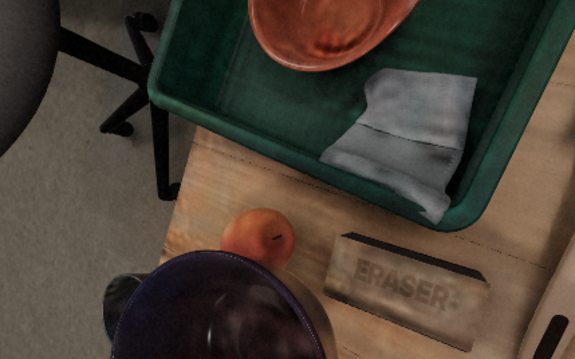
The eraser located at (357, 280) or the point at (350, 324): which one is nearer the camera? eraser located at (357, 280)
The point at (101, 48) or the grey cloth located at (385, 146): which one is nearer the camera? grey cloth located at (385, 146)
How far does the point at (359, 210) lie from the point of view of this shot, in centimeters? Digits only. 26.7
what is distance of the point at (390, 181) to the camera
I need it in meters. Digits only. 0.179
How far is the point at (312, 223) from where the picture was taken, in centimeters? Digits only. 29.3
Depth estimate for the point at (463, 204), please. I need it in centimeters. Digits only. 15.4
